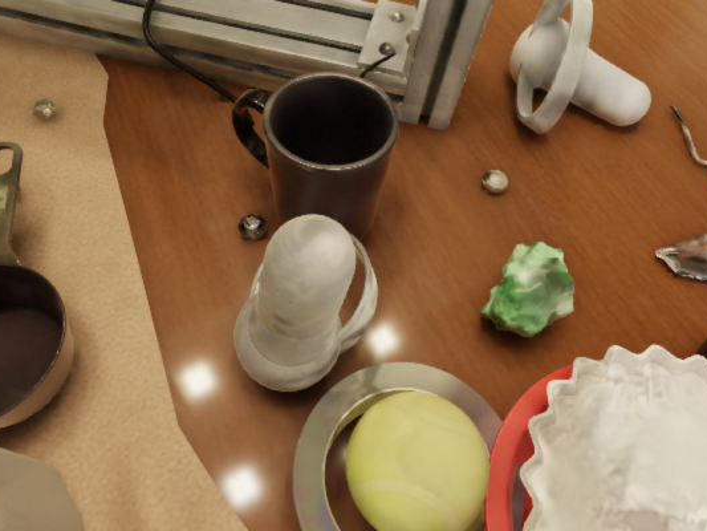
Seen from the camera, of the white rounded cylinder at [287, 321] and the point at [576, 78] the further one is the point at [576, 78].
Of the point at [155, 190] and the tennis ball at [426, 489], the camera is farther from the point at [155, 190].
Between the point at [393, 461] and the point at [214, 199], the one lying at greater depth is the point at [214, 199].
